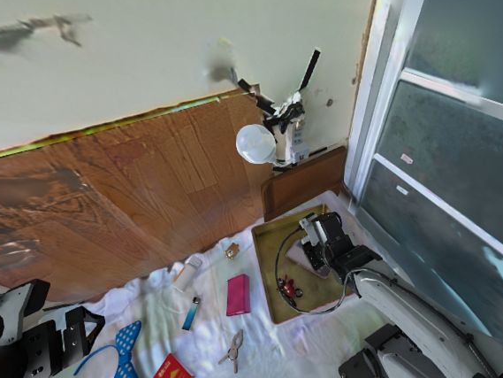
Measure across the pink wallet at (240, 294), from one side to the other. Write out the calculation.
Physical span ≈ 7.1 cm
Edge pixels: (227, 295), (250, 294)
Span in the image = √((250 - 227)² + (295 - 294)²) = 23 px
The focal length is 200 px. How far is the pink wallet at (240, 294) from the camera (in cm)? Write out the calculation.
Depth = focal length · physical span / span in the image = 200 · 7.1 / 23 = 61.7 cm
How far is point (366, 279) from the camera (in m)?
0.33
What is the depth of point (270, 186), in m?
0.66
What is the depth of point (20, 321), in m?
0.26
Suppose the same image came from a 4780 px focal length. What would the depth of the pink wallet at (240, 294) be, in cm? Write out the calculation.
Depth = focal length · physical span / span in the image = 4780 · 7.1 / 23 = 1475.6 cm
